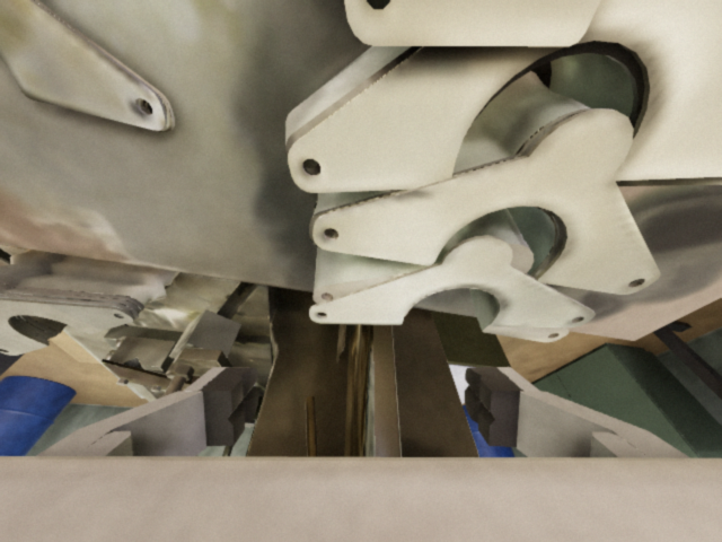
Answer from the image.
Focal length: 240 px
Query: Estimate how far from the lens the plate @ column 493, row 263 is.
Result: about 0.130 m
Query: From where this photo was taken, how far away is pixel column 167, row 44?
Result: about 0.113 m
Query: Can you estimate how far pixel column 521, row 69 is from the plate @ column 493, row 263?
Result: about 0.084 m
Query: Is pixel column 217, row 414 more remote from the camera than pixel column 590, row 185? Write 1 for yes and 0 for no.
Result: 0
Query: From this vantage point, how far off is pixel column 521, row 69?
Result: about 0.074 m
